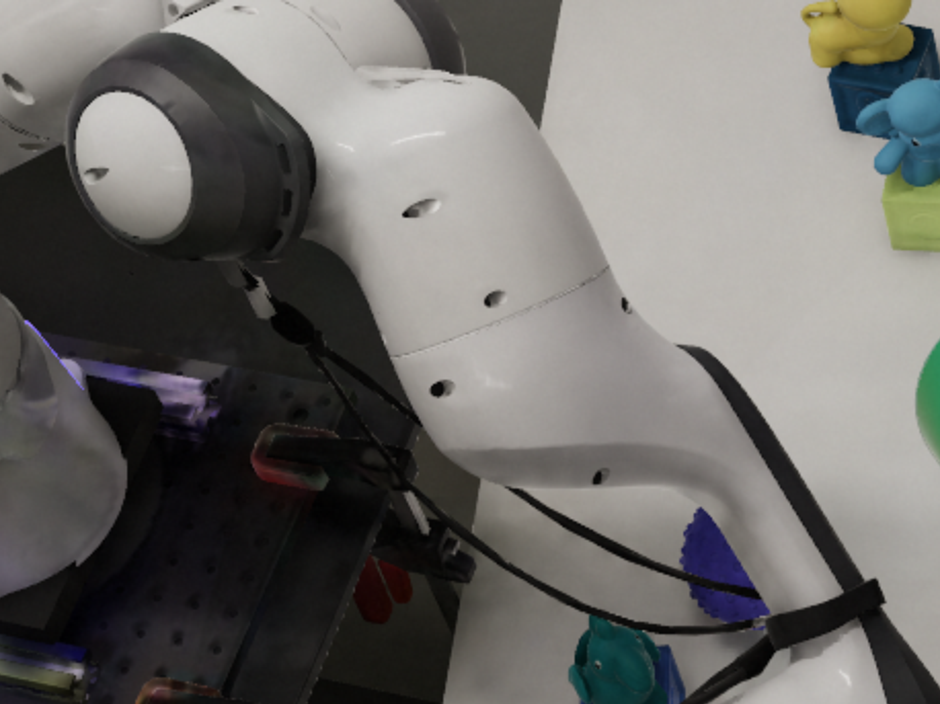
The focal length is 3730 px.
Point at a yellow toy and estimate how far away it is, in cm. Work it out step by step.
Position in the image: (877, 35)
Edge pixels: (808, 35), (911, 29)
Size in the image = √((911 - 808)² + (35 - 29)²) = 103 px
True size ≈ 6.6 cm
Depth = focal length × true size / size in the image = 3730 × 6.6 / 103 = 239.0 cm
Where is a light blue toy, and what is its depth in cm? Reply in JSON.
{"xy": [924, 146], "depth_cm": 227.5}
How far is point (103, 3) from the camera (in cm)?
172.8
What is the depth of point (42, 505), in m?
2.146
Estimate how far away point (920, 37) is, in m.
2.387
